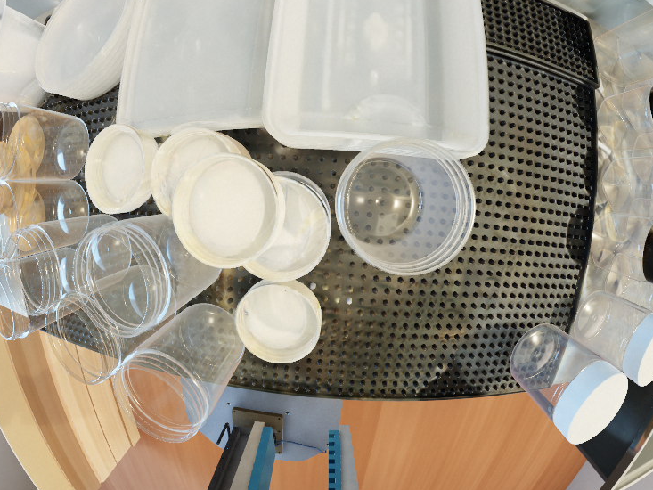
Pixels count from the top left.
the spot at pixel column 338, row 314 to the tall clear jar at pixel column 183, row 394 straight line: 0.13 meters
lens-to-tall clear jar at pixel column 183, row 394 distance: 0.13 meters
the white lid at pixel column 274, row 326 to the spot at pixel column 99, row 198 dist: 0.17 meters
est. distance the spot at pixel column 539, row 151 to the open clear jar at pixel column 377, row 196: 0.15 meters
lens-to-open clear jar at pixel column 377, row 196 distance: 0.20 meters
